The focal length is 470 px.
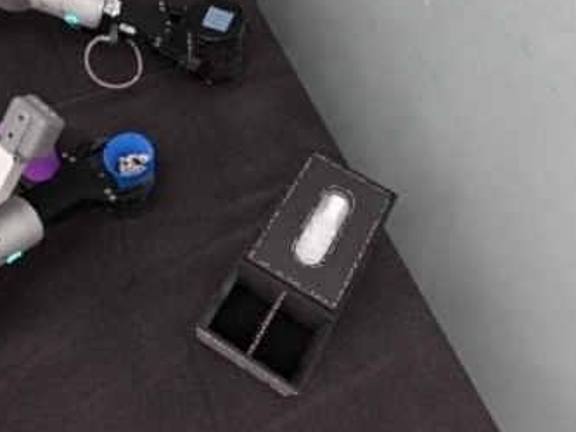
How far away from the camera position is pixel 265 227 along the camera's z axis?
1.797 feet

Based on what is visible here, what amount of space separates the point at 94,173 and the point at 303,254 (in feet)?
0.875

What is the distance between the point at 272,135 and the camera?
70.3 cm

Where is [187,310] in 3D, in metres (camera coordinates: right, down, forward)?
(-0.129, 0.116, 0.594)

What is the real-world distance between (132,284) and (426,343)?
0.383 m

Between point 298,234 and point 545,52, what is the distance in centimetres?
41.9

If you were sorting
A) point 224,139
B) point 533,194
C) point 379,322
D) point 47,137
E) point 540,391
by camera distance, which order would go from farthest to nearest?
point 540,391
point 533,194
point 224,139
point 379,322
point 47,137

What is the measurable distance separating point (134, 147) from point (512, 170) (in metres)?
0.585

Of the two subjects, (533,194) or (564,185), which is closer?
(564,185)

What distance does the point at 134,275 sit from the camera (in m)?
0.597

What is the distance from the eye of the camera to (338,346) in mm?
608

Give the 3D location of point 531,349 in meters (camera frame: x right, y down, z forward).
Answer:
(0.428, 0.232, 0.887)

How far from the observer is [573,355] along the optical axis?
2.623ft

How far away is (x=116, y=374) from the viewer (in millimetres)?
555

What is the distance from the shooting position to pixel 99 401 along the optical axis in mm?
543

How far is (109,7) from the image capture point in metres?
0.598

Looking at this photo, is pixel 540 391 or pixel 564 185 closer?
pixel 564 185
